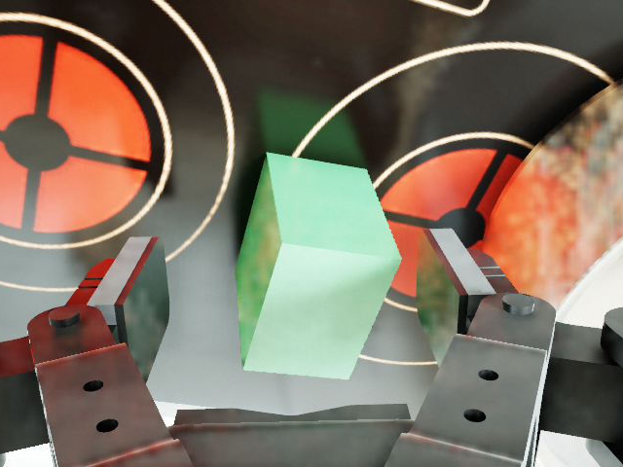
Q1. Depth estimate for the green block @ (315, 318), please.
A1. 15.0 centimetres

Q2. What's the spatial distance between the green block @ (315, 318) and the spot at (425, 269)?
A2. 2.6 centimetres

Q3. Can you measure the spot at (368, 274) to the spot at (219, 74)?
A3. 5.6 centimetres

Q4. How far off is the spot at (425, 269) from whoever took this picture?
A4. 14.8 centimetres

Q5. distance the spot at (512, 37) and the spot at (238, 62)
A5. 6.3 centimetres

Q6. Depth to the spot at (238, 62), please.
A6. 15.1 centimetres

